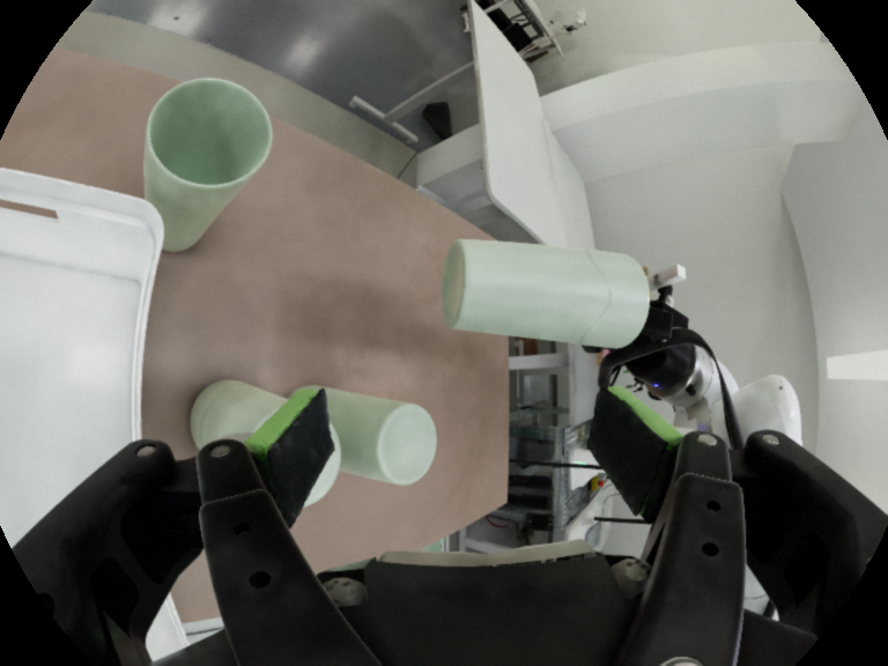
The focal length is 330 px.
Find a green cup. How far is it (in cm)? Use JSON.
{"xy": [479, 281], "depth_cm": 21.3}
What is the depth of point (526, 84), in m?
1.25
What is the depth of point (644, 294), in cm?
23.7
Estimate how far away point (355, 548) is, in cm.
36.7
